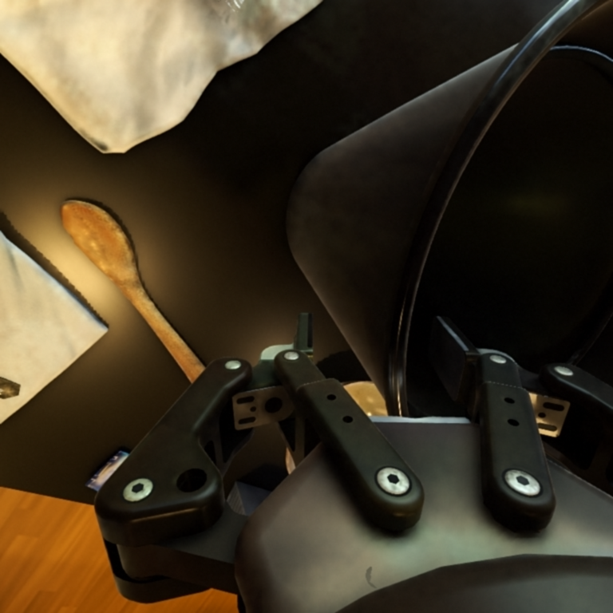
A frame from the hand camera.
Question: How far does the wooden spoon at 107,246 sit from the point at 8,425?
Answer: Looks like 20.2 centimetres.

Question: So how far is the point at 372,240 from the point at 191,76?
Answer: Estimated: 24.1 centimetres.

Question: Does the point at 372,240 appear closer to the camera than the point at 191,76 in this picture? Reply YES or NO.
Answer: YES.

Question: Please tell me the depth of the wooden spoon at 107,246 as seen from the camera.
Answer: It's about 32.2 centimetres away.

Question: At what distance from the camera does the point at 591,392 appear?
Answer: Looks like 10.5 centimetres.

Question: Please give distance of the point at 171,537 from the point at 240,532.
Answer: It comes to 1.4 centimetres.

Question: Report the depth value at the point at 240,532.
Answer: Around 7.0 centimetres.

Question: Ranking the point at 8,425 and the point at 171,537 by distance from the camera, which comes out farther?
Answer: Probably the point at 8,425.

